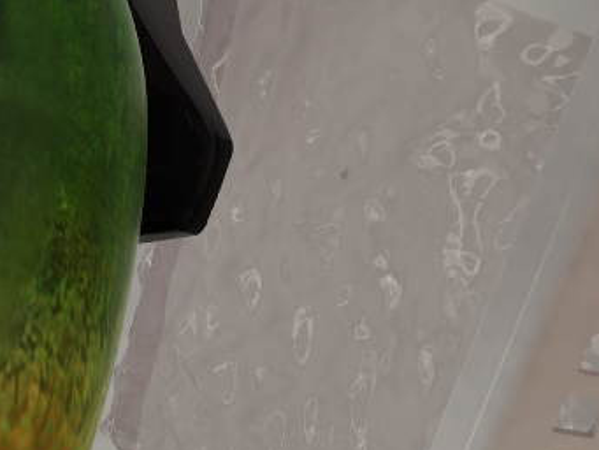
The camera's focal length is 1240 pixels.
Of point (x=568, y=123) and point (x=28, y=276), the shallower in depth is point (x=28, y=276).
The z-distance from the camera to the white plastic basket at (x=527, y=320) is 20 cm.
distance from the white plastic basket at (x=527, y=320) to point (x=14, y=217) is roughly 9 cm
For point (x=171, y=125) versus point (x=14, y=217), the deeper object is point (x=171, y=125).
